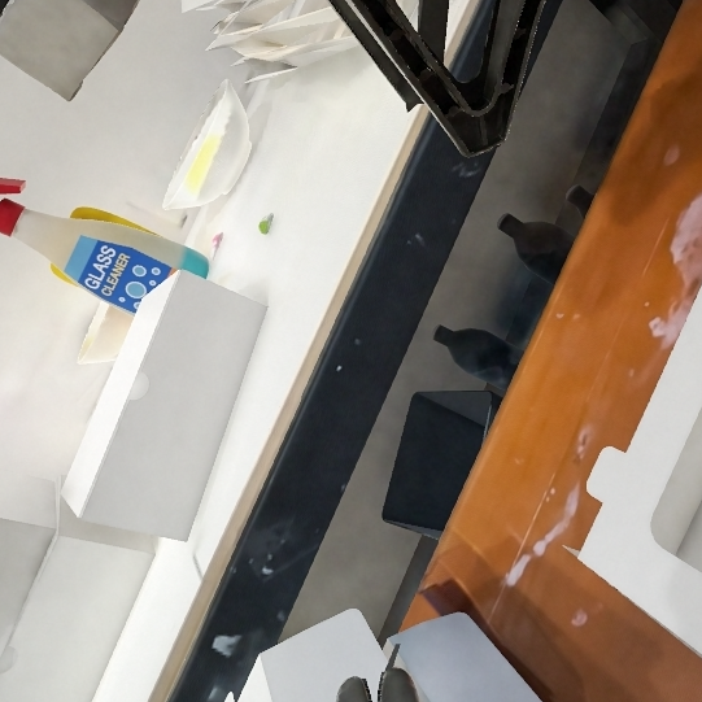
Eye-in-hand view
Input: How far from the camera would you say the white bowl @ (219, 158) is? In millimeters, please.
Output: approximately 630 millimeters
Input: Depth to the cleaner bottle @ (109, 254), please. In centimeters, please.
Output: approximately 56.7 centimeters
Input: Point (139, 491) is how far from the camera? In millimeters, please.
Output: approximately 349 millimeters
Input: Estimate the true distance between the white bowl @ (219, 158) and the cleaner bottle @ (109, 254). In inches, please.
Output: approximately 6.4 inches
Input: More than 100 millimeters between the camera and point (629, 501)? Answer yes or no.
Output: yes
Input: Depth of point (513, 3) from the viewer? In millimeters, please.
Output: approximately 131 millimeters
